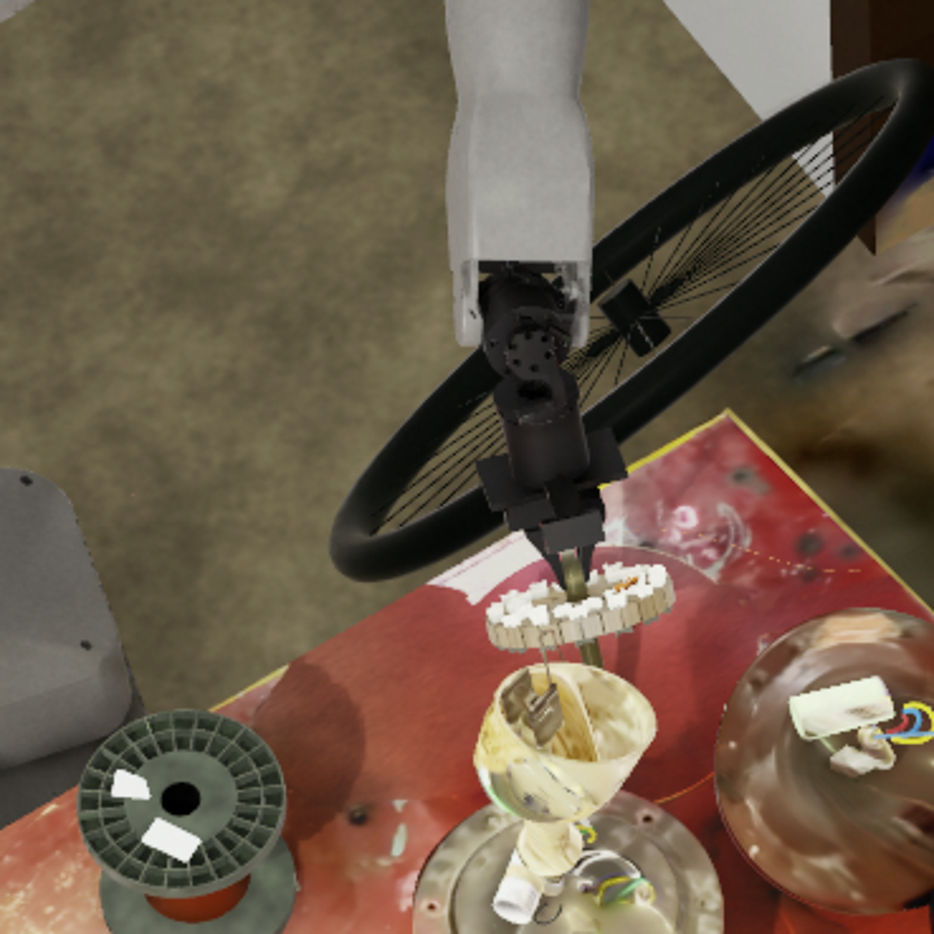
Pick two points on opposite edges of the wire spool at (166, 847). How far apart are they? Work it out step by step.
True span ≈ 13.4 cm
Edges: (96, 862), (283, 824)
Span in the image = √((283 − 96)² + (862 − 824)²) = 191 px
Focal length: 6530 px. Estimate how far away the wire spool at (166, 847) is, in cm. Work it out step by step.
Distance = focal length × true span ÷ span in the image = 6530 × 13.4 ÷ 191 = 458.1 cm
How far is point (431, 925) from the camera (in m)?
4.646
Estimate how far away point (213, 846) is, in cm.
462.5
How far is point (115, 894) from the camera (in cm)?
472.7
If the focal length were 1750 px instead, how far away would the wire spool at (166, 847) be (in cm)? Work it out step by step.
Distance = focal length × true span ÷ span in the image = 1750 × 13.4 ÷ 191 = 122.8 cm
